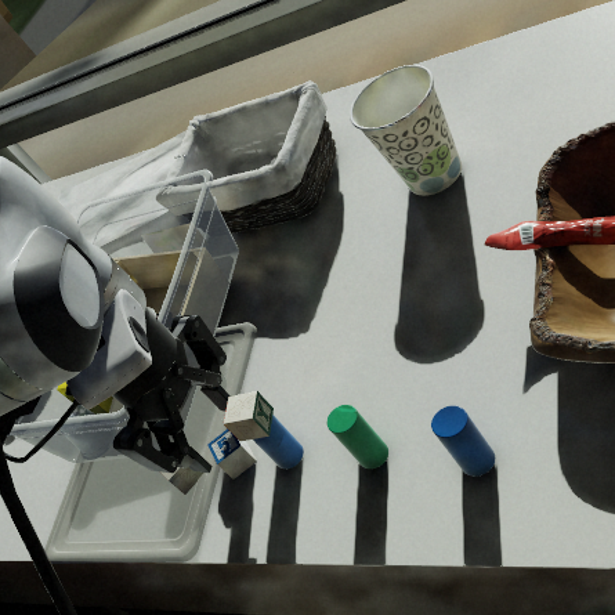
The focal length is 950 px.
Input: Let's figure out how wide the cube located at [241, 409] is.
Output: about 1.7in
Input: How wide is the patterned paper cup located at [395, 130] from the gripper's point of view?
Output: about 2.9in
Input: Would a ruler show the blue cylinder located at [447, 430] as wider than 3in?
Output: no
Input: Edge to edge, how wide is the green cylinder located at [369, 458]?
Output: about 1.1in
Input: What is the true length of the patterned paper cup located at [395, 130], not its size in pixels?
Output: about 5.2in
